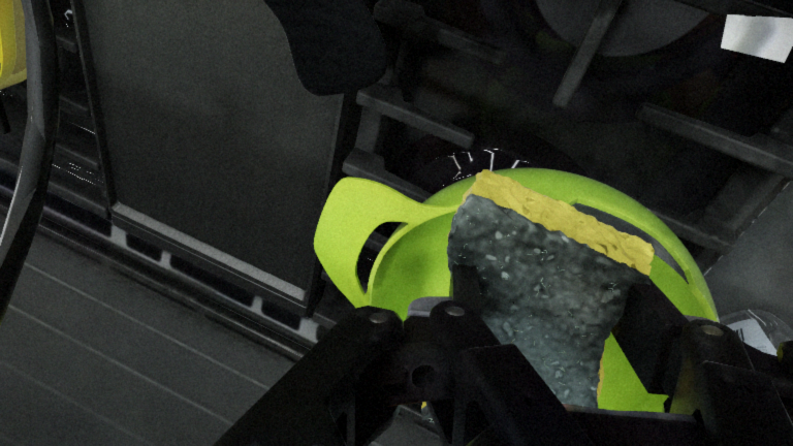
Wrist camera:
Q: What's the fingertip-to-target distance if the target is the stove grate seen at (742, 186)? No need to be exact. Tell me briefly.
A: About 0.20 meters from the stove grate seen at (742, 186).
